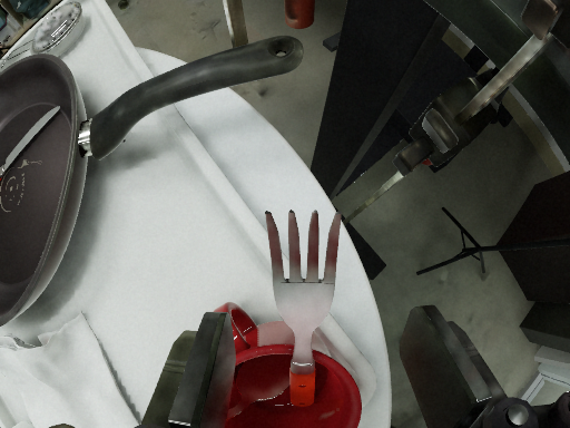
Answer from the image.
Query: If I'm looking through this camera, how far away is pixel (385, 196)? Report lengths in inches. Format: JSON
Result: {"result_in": 38.8}
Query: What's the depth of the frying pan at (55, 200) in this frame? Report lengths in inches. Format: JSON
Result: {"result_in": 8.9}
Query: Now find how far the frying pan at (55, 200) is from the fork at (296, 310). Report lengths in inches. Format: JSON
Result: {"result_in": 10.8}
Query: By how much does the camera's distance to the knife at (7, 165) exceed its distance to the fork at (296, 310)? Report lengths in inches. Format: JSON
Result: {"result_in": 4.5}
